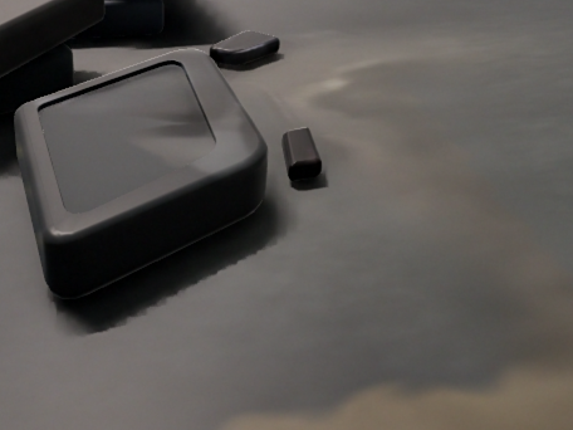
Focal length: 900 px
Question: What's the camera's distance to the small flat dark slab at (253, 47)?
A) 2.9 inches B) 13.3 inches C) 28.7 inches D) 6.2 inches
Answer: B

Question: Depth to the grey rounded slab at (125, 166), please.
A) 40.2 inches B) 18.9 inches C) 85.6 inches D) 8.9 inches
Answer: D

Question: At what distance from the camera does the spot at (309, 25) appear?
A) 15.2 inches B) 34.8 inches C) 23.0 inches
Answer: A

Question: Measure the tiny dark block at (305, 154) to the spot at (309, 25), straight line.
A) 5.5 inches B) 2.6 inches
Answer: A

Question: Say which is more distant from the camera: the spot at (456, 414) or the tiny dark block at (305, 154).
A) the spot at (456, 414) B) the tiny dark block at (305, 154)
Answer: B

Question: Measure the spot at (456, 414) to the small flat dark slab at (253, 47), straight line.
A) 4.2 inches B) 7.7 inches
Answer: B

